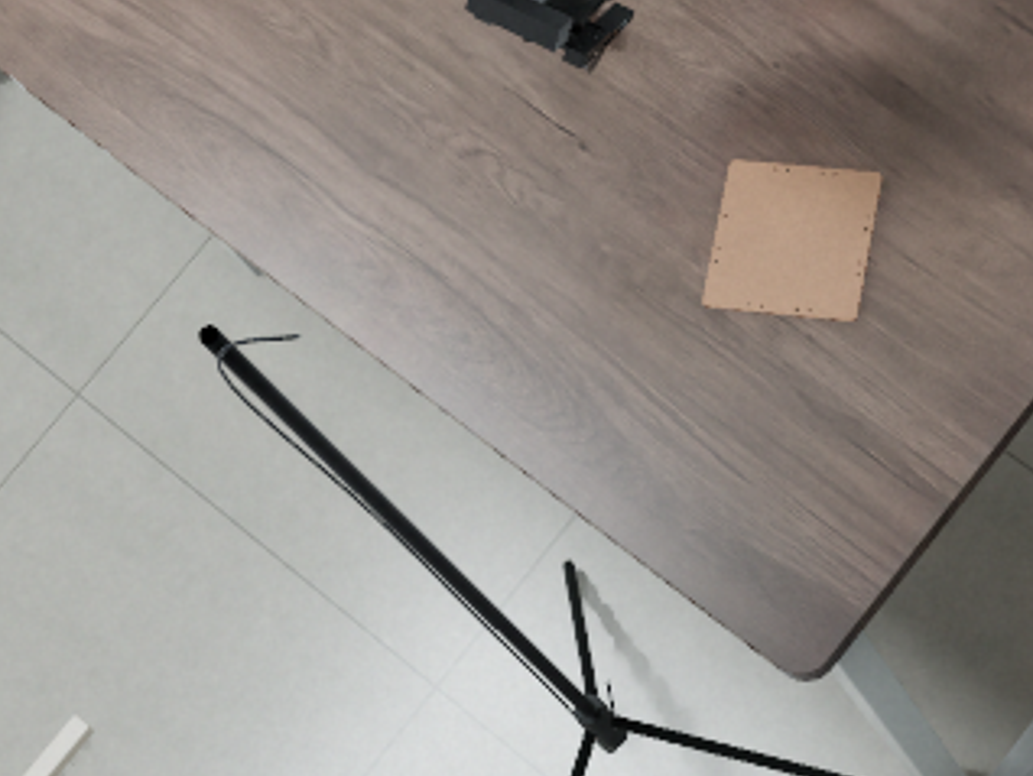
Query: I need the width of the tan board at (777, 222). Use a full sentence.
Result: The span of the tan board at (777, 222) from edge to edge is 0.5 feet.
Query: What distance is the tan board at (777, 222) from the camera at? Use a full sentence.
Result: The camera depth at the tan board at (777, 222) is 11.6 feet.
